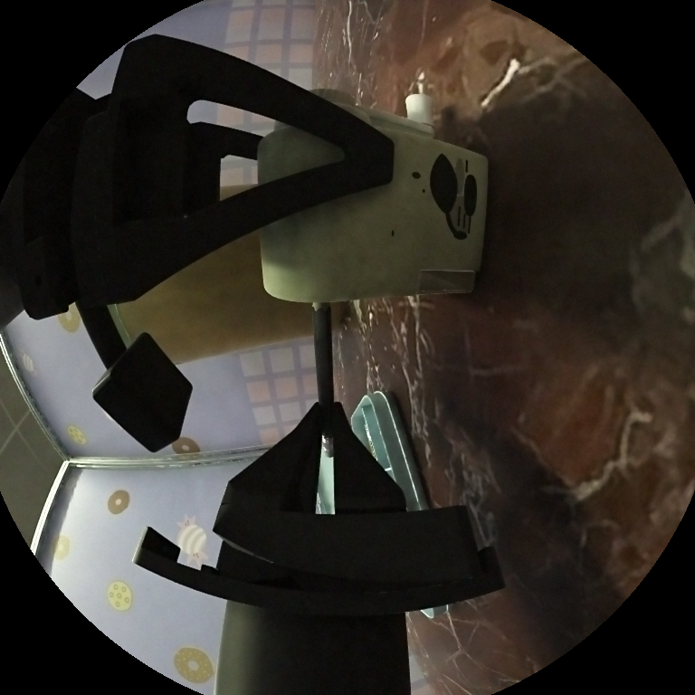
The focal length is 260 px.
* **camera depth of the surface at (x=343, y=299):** 8.3 cm
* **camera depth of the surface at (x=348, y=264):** 7.7 cm
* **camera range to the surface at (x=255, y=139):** 8.4 cm
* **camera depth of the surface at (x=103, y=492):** 43.5 cm
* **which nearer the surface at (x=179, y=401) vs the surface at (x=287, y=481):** the surface at (x=287, y=481)
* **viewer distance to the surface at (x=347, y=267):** 7.7 cm
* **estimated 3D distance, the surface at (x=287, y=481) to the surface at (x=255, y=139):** 13.4 cm
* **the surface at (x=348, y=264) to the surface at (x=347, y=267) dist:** 0.1 cm
